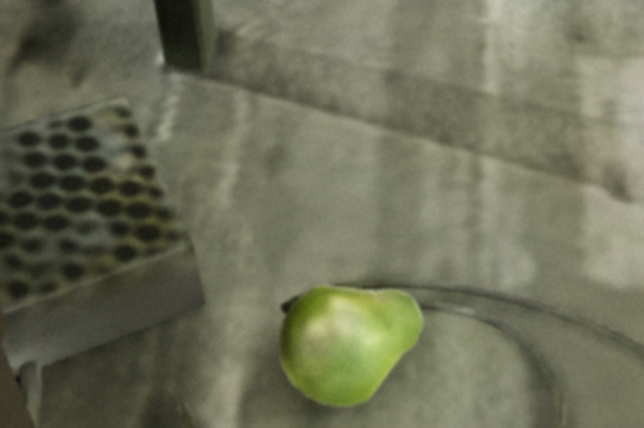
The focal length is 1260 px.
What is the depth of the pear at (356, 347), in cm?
71.9
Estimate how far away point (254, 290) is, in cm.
78.4
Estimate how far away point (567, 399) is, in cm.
75.1
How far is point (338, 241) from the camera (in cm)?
81.3
